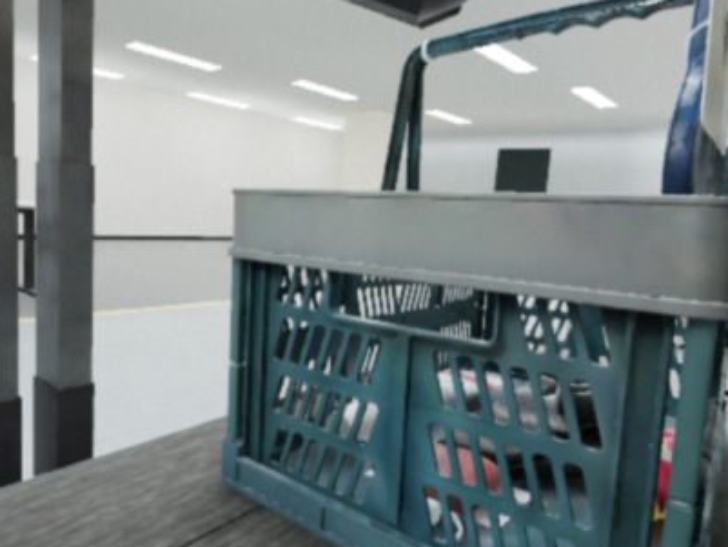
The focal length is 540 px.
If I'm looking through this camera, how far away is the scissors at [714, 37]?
Close to 176 mm.

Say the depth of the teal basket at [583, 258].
158 mm, roughly.

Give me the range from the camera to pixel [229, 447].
Roughly 259 mm from the viewpoint.

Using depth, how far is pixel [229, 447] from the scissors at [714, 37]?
Looks like 255 mm.

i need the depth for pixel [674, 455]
150 mm from the camera.

